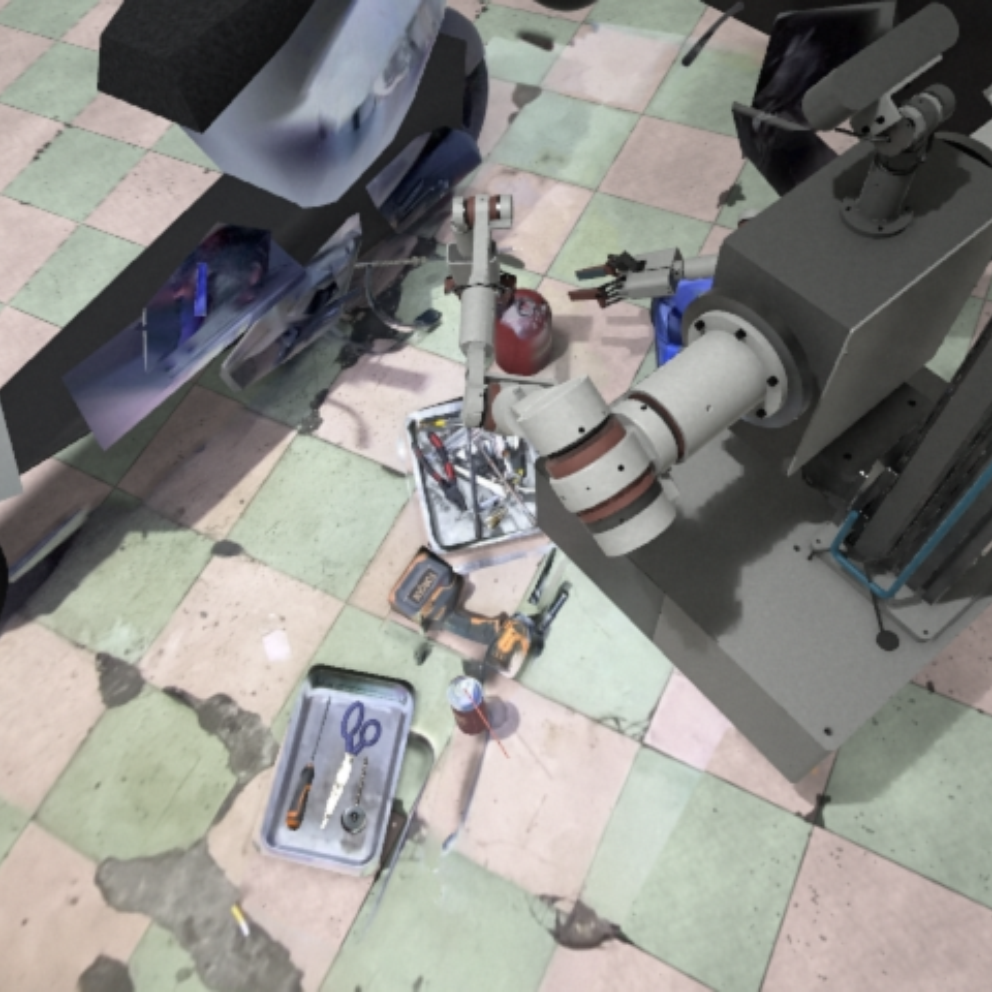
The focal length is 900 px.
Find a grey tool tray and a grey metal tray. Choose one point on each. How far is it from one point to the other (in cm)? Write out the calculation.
Grey tool tray: pixel (437, 523), depth ≈ 175.8 cm
Grey metal tray: pixel (377, 689), depth ≈ 160.4 cm
Offset across the image ≈ 31.0 cm
Depth offset = 175.8 − 160.4 = 15.4 cm
Distance = √(offset across the image² + depth offset²) = √(31.0² + 15.4²) = 34.6 cm
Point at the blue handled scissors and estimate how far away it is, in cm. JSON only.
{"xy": [346, 767], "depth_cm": 153.4}
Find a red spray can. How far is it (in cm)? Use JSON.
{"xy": [463, 693], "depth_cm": 140.3}
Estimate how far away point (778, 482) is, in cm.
129.3
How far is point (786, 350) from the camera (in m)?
0.881
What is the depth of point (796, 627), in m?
1.186
